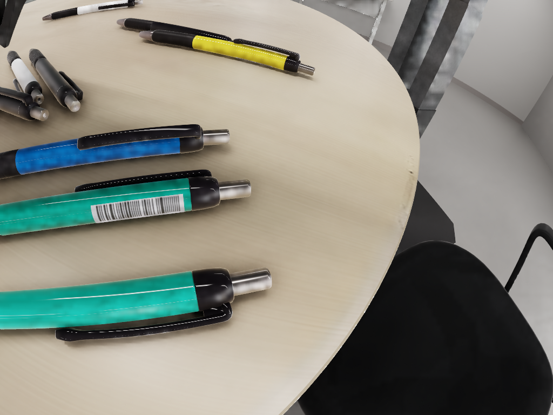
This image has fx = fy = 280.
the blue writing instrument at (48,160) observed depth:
0.082 m
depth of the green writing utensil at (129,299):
0.058 m
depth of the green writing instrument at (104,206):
0.074 m
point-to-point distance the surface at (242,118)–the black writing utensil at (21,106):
0.119 m
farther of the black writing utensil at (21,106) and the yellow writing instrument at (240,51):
the yellow writing instrument
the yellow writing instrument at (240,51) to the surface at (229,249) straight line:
0.149 m
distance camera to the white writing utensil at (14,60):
0.128 m
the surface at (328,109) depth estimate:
0.154 m
